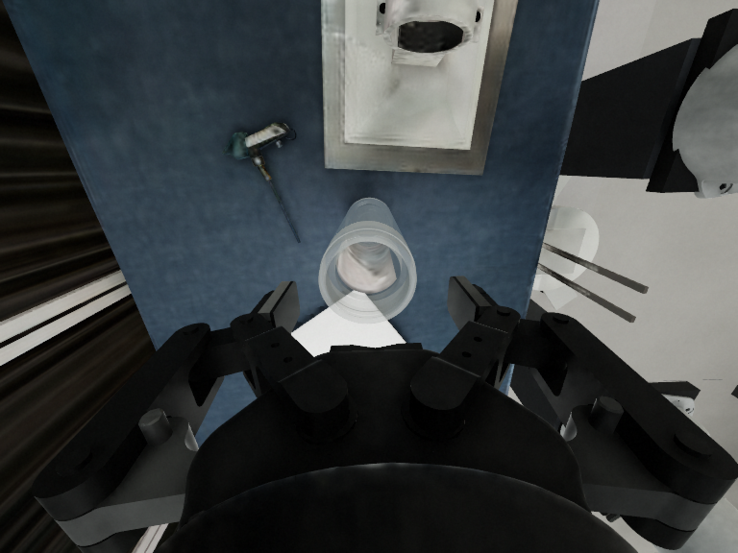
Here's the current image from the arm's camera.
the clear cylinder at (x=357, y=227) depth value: 16.9cm.
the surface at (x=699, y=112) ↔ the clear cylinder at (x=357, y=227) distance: 39.6cm.
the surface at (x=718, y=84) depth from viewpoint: 26.2cm.
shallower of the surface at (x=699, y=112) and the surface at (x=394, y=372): The surface at (x=394, y=372).
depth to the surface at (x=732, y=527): 30.4cm.
